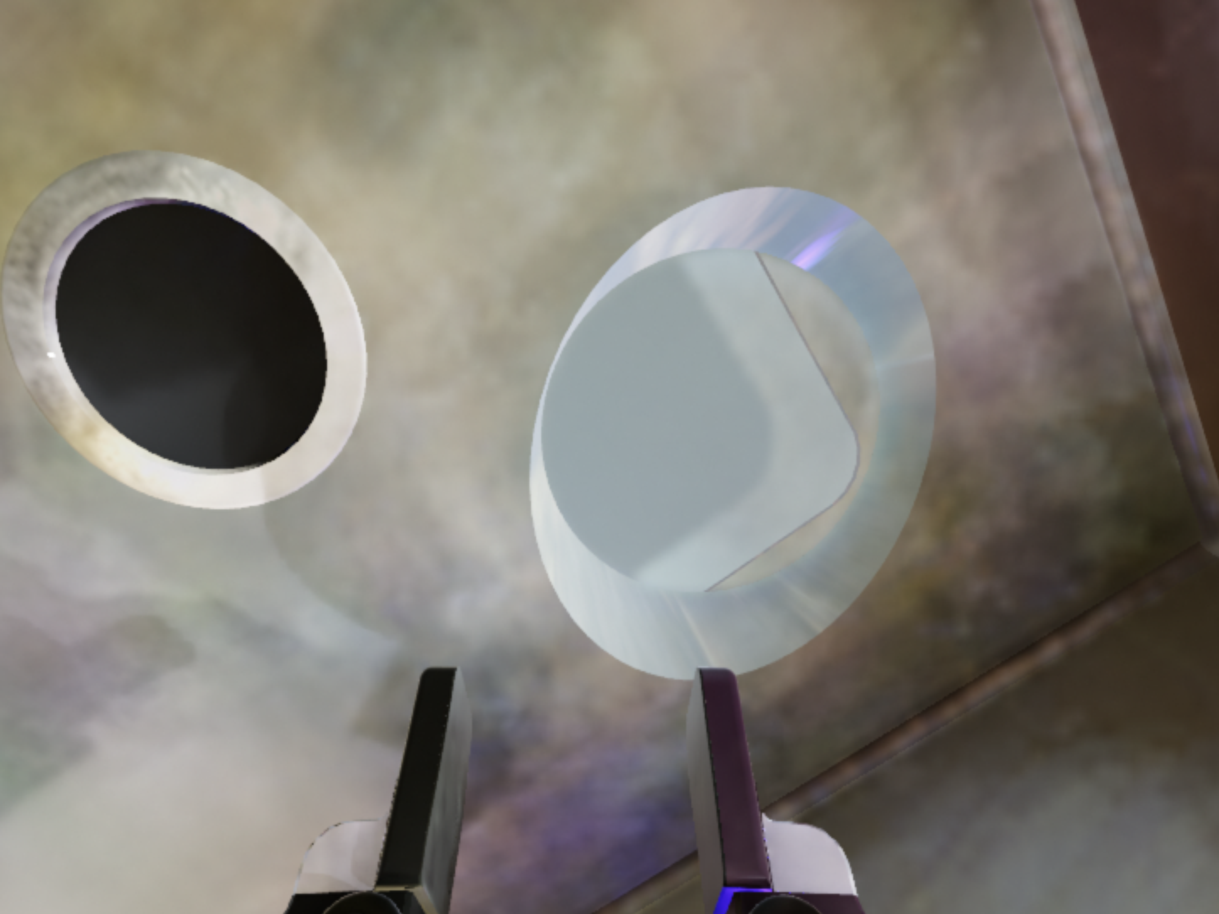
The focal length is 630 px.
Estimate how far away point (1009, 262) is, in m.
0.205
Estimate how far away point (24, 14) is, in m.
0.162
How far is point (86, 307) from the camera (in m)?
0.199
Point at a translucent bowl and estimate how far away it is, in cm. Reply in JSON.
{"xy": [683, 478], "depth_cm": 22.2}
